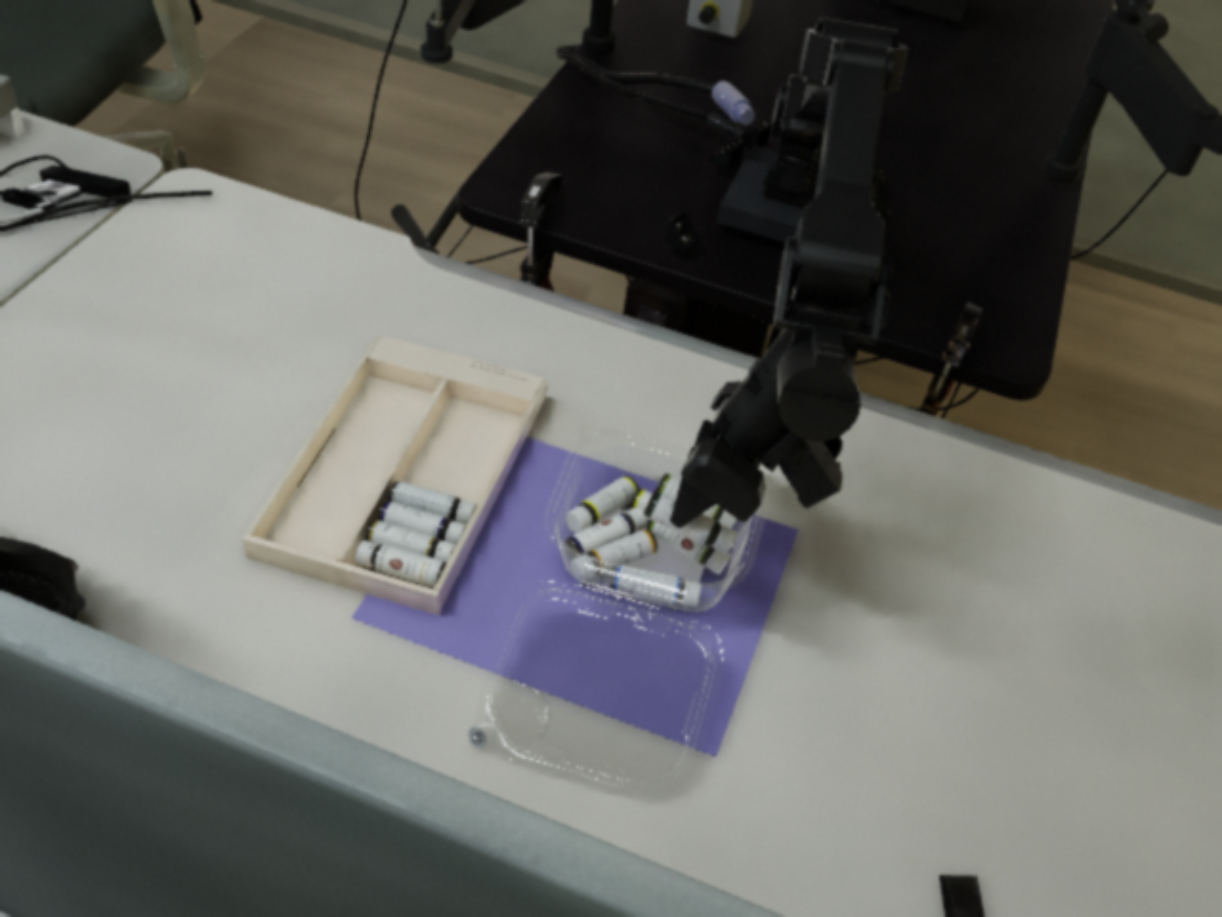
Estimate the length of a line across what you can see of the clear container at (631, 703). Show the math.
True size ≈ 16.2 cm
Edge pixels: (533, 584), (721, 640)
Size in the image = √((721 − 533)² + (640 − 584)²) = 196 px
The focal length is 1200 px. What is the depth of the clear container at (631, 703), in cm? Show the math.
Distance from the camera = focal length × true size ÷ size in the image = 1200 × 16.2 ÷ 196 = 99.2 cm
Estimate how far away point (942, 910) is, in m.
0.887
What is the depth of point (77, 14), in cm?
217.4
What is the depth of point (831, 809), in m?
0.934
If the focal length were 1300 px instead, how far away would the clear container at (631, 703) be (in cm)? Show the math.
Distance from the camera = focal length × true size ÷ size in the image = 1300 × 16.2 ÷ 196 = 107.4 cm
